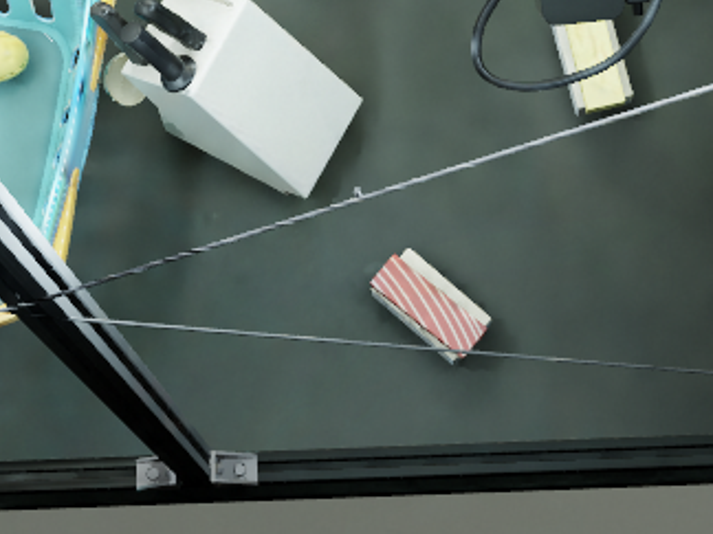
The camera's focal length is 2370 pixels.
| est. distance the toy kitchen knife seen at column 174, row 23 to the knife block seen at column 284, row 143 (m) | 0.13 |
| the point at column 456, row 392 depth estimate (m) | 1.52 |
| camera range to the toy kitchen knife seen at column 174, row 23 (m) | 1.41 |
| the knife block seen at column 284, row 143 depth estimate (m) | 1.49 |
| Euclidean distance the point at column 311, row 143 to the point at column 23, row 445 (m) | 0.27 |
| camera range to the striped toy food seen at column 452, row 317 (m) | 1.49 |
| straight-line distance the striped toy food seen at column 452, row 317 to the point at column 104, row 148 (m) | 0.26 |
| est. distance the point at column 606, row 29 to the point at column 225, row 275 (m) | 0.29 |
